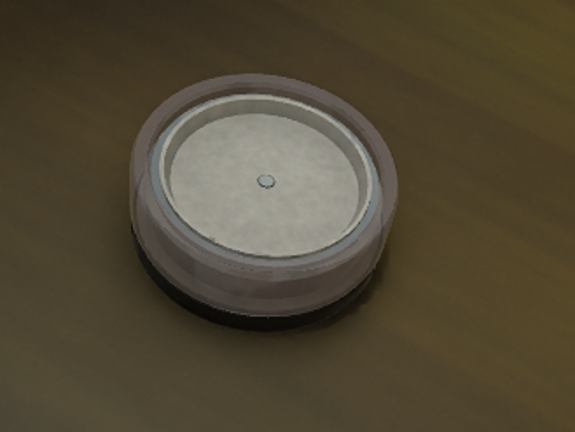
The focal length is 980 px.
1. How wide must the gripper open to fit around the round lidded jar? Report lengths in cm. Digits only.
5.7
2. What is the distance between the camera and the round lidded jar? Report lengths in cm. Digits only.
21.6
